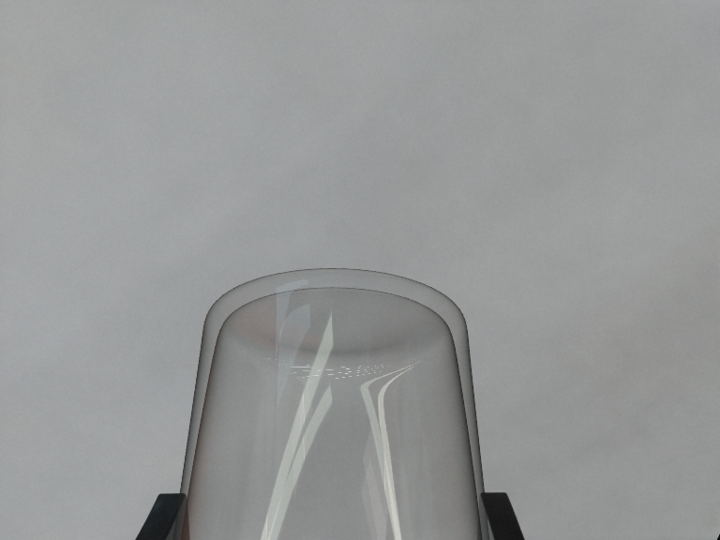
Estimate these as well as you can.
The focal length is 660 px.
(1) For this image, determine the depth of the surface at x=77, y=276. In cm, please.
Solution: 24.4 cm
(2) Is the separation between the surface at x=422, y=269 and the camera under 11 cm?
Solution: no
(3) How far off is the surface at x=282, y=7 from whoever took this picture (cm)?
Solution: 21.7 cm
(4) How far is the surface at x=284, y=230 from where the picture was taken (cm)?
Solution: 23.9 cm
